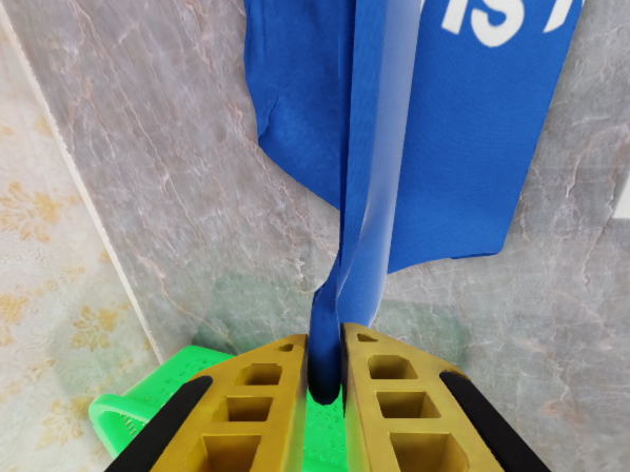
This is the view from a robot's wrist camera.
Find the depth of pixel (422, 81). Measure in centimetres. 12.4
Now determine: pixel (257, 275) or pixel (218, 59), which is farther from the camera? pixel (257, 275)
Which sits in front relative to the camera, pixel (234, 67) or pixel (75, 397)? pixel (234, 67)
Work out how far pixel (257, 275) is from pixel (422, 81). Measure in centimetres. 20.5
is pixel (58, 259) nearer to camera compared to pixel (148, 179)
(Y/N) N
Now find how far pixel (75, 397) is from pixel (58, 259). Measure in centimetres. 15.4
